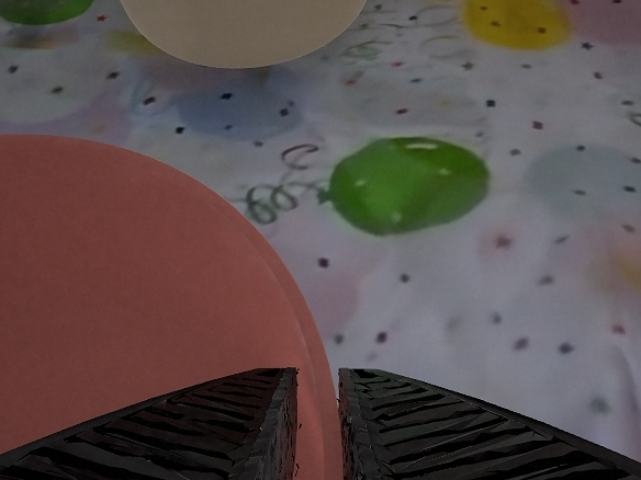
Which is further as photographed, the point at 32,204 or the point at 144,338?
the point at 144,338

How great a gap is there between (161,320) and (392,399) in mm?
75

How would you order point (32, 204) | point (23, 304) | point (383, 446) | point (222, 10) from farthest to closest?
point (222, 10)
point (23, 304)
point (32, 204)
point (383, 446)

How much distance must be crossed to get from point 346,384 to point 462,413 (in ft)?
0.05

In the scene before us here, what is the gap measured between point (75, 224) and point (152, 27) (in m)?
0.14

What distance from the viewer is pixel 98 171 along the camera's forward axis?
4.21 inches

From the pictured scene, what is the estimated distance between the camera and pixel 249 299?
0.359ft

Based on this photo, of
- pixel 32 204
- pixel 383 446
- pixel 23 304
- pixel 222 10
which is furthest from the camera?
pixel 222 10

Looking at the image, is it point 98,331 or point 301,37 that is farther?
point 301,37

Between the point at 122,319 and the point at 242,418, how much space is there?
77mm

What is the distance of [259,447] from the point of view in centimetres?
6.0

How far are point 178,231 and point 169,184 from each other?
1.3 cm

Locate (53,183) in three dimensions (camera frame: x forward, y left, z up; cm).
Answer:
(11.2, 4.5, 1.0)

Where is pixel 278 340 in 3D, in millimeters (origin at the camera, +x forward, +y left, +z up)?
(108, 7, -16)

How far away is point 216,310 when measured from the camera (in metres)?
0.13

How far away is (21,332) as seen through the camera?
0.14 m

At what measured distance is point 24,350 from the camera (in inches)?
5.48

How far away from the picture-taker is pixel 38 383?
0.447 feet

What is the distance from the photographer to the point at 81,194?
0.11 m

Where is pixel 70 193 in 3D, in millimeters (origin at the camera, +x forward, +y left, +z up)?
(114, 43, 8)

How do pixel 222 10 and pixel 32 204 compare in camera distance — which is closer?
pixel 32 204

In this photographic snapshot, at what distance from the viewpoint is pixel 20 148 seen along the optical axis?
0.11m
